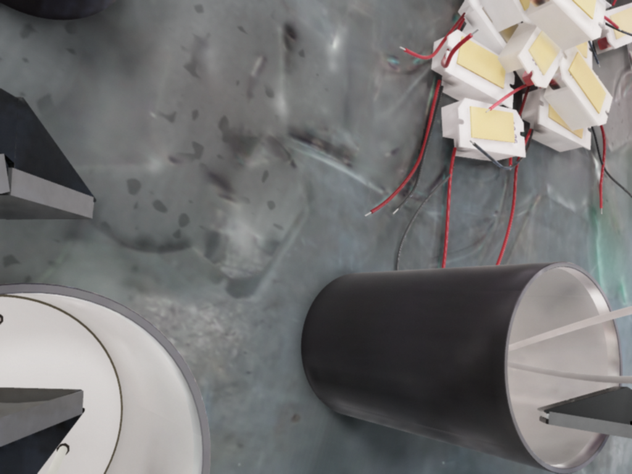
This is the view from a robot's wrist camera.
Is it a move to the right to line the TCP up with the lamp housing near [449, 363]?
Yep.
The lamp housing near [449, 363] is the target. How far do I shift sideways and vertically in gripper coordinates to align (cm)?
12.9 right and 3.1 down
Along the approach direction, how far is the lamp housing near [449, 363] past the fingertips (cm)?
14.2
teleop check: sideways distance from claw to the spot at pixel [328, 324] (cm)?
6.2 right
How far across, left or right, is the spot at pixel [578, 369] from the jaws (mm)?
211 right
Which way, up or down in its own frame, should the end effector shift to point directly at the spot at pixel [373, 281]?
up
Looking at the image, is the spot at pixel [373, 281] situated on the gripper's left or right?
right
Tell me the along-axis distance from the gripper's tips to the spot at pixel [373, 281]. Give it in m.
0.222
